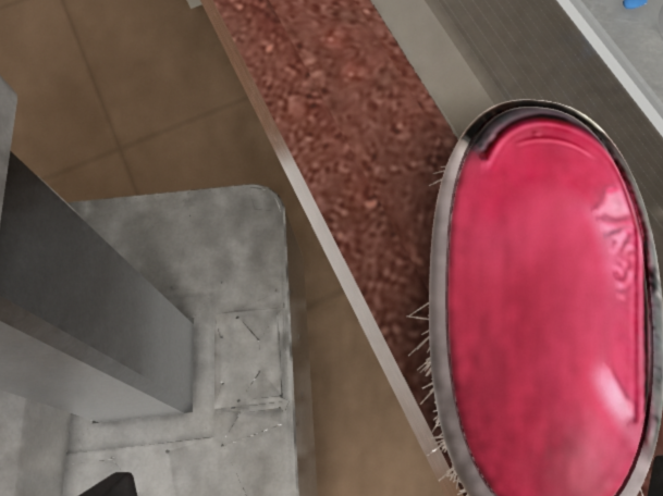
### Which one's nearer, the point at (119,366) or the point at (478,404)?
It looks like the point at (478,404) is nearer.

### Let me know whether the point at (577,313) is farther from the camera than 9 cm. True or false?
true

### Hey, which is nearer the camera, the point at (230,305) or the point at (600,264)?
The point at (600,264), I think.

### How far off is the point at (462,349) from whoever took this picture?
About 17.9 cm.

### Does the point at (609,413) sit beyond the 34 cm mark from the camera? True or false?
false

